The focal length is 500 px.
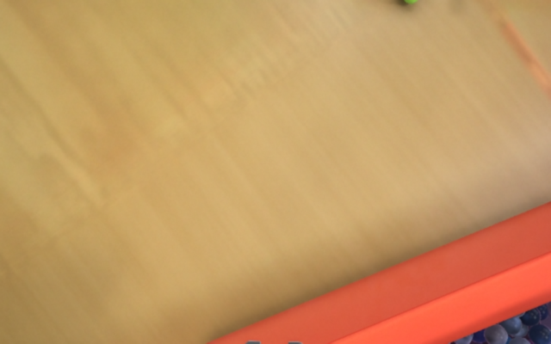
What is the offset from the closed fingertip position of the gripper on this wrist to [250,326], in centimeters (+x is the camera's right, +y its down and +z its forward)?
(-0.9, 1.8, 8.4)

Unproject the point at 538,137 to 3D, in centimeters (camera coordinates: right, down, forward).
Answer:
(10.2, -1.4, 19.4)

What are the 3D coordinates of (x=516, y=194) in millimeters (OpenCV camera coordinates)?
(93, 9, 194)

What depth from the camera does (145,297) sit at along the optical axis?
0.193 metres

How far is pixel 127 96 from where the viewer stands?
0.637 feet

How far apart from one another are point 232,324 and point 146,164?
0.070 meters

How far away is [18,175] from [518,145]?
19.4 cm

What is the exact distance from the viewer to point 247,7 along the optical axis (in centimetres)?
19.5

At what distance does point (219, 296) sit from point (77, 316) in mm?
55

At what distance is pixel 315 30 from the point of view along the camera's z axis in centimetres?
19.5

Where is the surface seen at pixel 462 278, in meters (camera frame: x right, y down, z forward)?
(0.055, 0.031, 0.147)

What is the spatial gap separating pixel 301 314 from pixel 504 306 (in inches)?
2.67

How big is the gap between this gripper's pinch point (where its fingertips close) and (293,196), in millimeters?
94

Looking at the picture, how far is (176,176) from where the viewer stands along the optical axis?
0.635 feet

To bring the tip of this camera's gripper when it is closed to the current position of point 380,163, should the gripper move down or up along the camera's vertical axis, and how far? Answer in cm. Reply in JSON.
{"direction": "up", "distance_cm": 4.4}

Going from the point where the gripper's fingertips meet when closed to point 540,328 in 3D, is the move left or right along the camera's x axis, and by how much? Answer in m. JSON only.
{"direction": "right", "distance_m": 0.089}

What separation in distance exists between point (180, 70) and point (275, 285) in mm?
91

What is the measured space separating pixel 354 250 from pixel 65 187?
0.115 m

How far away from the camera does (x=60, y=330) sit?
0.192 m

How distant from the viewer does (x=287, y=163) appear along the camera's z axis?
0.194 metres

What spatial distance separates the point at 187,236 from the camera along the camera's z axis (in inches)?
7.60

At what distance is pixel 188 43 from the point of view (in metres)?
0.195
